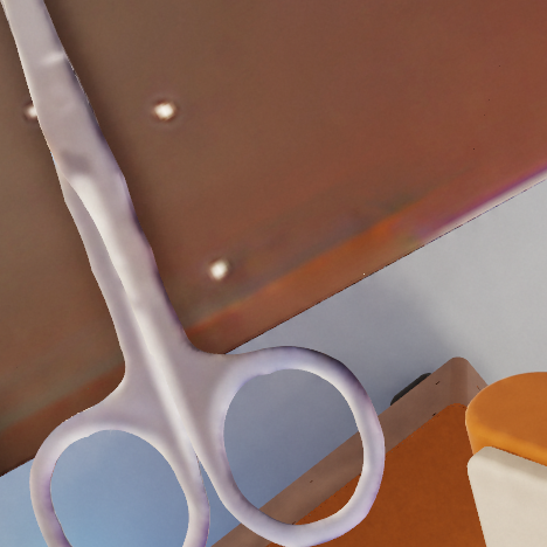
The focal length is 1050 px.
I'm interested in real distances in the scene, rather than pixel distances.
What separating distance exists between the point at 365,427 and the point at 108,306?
38mm

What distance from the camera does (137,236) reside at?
0.14 meters

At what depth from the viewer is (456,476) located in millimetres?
745

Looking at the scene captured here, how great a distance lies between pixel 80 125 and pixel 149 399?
3.8 centimetres

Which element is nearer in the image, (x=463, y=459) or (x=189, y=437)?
(x=189, y=437)

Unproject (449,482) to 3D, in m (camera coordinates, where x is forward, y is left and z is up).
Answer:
(0.747, -0.125, -0.148)

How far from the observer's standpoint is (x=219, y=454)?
0.14m

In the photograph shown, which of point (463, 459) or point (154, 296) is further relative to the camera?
point (463, 459)

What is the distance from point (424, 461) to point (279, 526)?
2.039 feet

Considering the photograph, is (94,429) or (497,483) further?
(94,429)

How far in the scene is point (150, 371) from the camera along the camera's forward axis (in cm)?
14.3

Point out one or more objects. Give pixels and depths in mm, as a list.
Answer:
- small silver scissors (159, 408): 144 mm

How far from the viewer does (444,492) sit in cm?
74.8

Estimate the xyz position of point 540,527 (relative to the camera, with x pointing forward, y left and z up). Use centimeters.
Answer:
(12.1, -3.1, -2.9)

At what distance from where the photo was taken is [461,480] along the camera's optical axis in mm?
745

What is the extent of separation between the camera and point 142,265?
14.1cm

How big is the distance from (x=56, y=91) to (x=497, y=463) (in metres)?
0.07

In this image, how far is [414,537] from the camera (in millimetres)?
757
